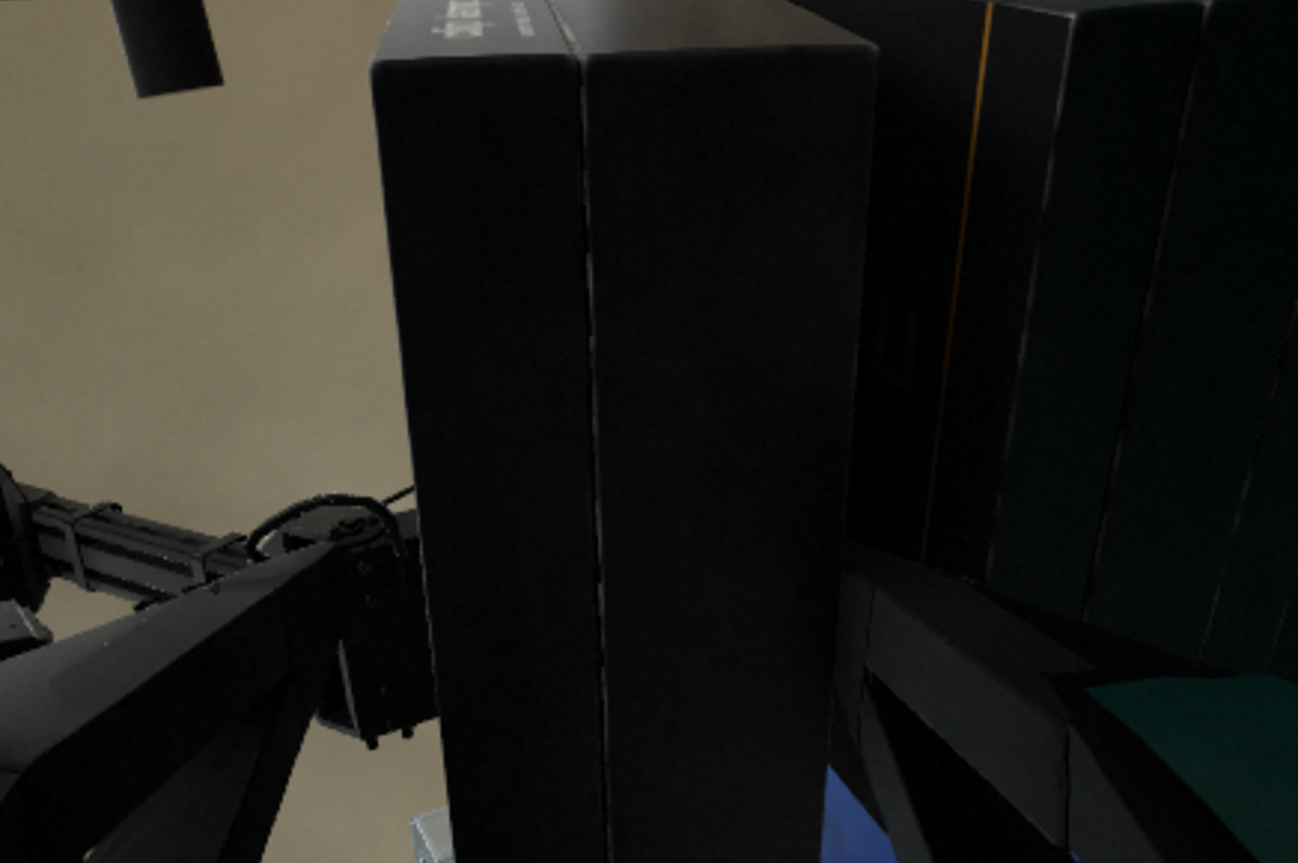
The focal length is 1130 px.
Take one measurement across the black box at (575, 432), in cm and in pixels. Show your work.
Real size: about 5.1 cm
Edges: (407, 432), (851, 432)
Size in the image = 851 - 407 = 444 px
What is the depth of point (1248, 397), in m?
0.168
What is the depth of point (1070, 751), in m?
0.089
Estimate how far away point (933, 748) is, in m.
0.133
